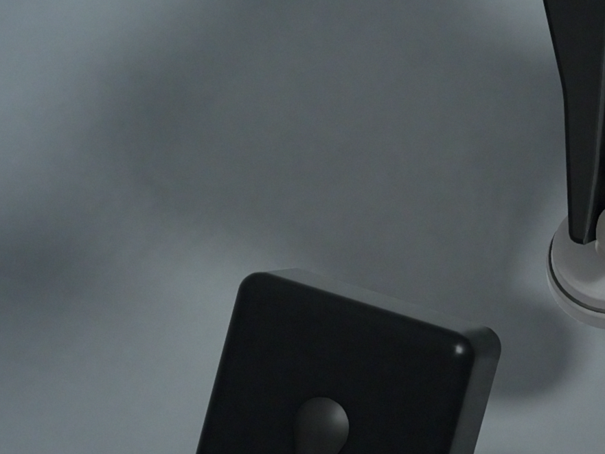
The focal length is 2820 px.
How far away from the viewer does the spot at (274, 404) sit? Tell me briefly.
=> The spot at (274, 404) sits about 46.1 centimetres away.
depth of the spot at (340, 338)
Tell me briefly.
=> About 45.6 centimetres.
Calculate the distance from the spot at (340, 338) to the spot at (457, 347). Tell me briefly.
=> I'd say 1.9 centimetres.
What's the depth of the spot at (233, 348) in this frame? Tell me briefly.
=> Approximately 46.3 centimetres.
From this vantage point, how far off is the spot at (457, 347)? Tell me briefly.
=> It's about 45.1 centimetres away.
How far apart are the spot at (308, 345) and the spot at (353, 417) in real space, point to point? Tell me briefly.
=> 1.4 centimetres or so.
